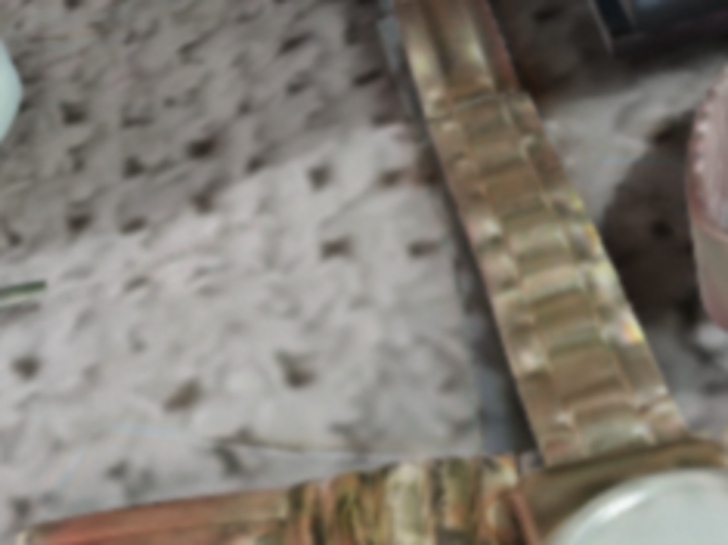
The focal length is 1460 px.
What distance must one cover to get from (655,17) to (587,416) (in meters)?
0.080

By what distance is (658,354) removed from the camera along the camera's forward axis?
0.606 feet

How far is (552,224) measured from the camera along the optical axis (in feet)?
0.656

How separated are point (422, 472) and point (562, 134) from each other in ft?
0.226

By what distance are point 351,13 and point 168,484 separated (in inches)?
4.22

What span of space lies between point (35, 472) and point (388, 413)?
49 millimetres

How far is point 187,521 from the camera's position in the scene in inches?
6.86

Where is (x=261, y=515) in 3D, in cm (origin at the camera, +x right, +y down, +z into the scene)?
(-1.2, 2.9, 17.3)

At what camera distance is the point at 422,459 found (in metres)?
0.181

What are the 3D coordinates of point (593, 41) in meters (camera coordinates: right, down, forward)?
(0.035, -0.036, 0.237)

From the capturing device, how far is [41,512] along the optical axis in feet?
0.621

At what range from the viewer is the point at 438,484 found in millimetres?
169

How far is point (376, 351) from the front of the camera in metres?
0.197

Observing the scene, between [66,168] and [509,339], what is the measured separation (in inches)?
3.93

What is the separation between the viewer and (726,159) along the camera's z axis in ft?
0.641

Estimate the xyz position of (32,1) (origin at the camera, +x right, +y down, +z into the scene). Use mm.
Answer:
(-68, -56, 300)

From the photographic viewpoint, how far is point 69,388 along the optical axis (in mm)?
206
